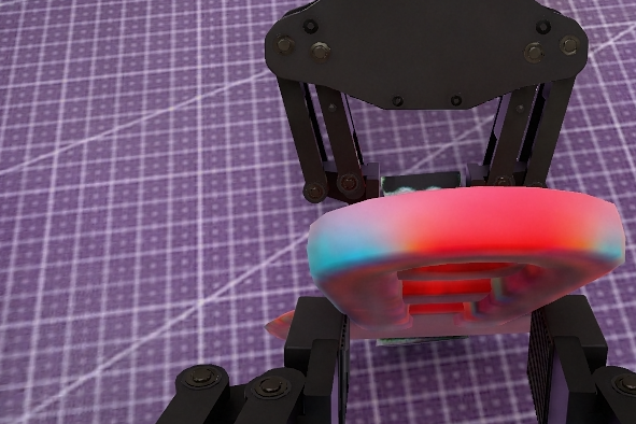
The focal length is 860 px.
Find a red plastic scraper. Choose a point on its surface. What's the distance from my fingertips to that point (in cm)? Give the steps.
Where the fingertips would meet: at (439, 331), depth: about 15.1 cm
Red plastic scraper: at (491, 248), depth: about 8.5 cm
Forward = object depth - fingertip depth = 8.5 - 15.1 = -6.6 cm
Right of the fingertips: about 0.2 cm
Down from the fingertips: about -2.2 cm
Straight-line distance = sqrt(forward^2 + right^2 + down^2) = sqrt((-6.6)^2 + 0.2^2 + (-2.2)^2) = 7.0 cm
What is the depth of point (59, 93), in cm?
32.0
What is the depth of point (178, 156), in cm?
30.3
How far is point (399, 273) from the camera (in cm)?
11.0
